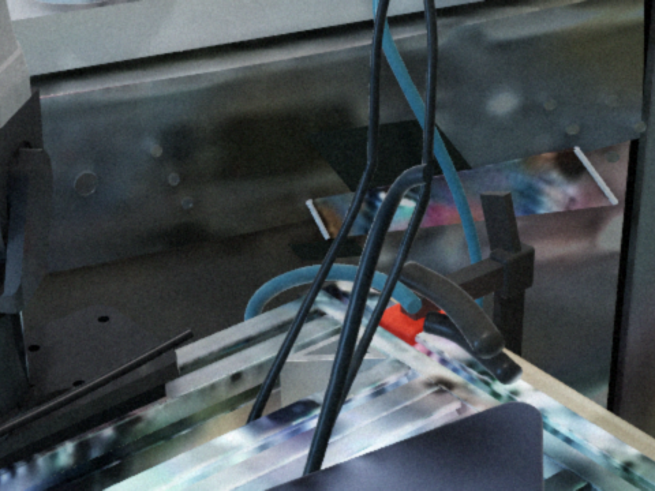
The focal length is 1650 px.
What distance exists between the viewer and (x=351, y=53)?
1069 mm

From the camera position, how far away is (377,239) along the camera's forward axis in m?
0.564

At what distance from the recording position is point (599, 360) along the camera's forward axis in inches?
51.21

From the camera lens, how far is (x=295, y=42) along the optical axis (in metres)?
1.066

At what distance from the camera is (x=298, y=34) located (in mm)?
1078

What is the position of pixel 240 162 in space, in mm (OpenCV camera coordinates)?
(-56, -53, 1062)

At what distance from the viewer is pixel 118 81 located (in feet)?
3.331

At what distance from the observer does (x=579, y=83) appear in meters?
1.158

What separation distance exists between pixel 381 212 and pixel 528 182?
2.041 ft

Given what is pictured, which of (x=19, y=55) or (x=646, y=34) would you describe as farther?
(x=646, y=34)

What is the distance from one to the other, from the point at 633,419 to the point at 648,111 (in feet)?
0.946

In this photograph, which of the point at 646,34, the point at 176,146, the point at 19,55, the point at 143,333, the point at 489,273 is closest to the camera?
the point at 19,55

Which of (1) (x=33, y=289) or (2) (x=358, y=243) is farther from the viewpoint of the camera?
(2) (x=358, y=243)

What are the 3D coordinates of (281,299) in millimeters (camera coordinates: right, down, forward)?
(-31, 37, 1130)

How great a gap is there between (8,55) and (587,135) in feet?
1.900

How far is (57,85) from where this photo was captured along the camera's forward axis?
1010mm

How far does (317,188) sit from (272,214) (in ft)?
0.115
